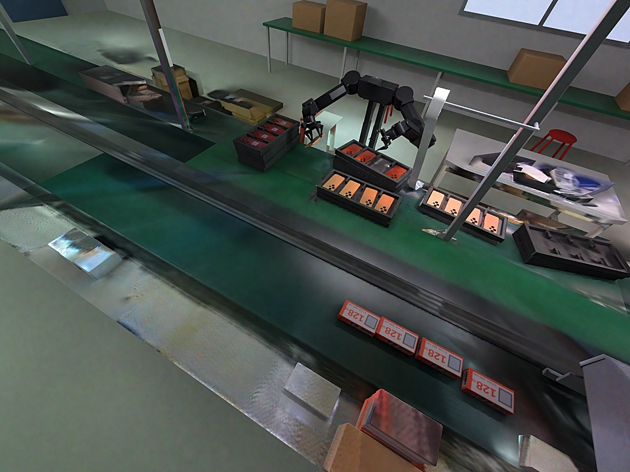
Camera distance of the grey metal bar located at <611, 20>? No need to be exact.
2ft
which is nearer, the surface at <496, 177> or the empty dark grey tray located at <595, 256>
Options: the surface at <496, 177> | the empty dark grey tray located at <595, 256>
the surface at <496, 177>
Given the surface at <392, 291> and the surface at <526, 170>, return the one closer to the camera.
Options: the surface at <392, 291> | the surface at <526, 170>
the surface at <392, 291>
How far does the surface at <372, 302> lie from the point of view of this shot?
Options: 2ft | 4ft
4ft
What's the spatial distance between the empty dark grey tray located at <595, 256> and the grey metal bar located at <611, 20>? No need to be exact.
4ft
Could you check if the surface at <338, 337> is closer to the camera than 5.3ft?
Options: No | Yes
Yes
